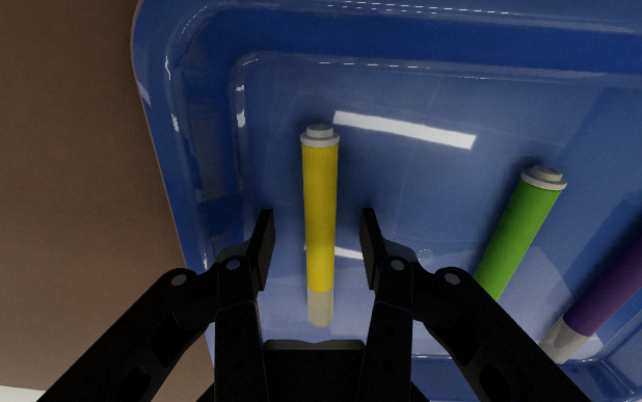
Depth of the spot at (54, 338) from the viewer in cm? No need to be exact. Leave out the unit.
21
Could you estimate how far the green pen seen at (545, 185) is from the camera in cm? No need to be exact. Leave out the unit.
11
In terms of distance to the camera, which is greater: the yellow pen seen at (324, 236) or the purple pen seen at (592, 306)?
purple pen
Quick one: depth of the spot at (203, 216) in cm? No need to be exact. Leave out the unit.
11
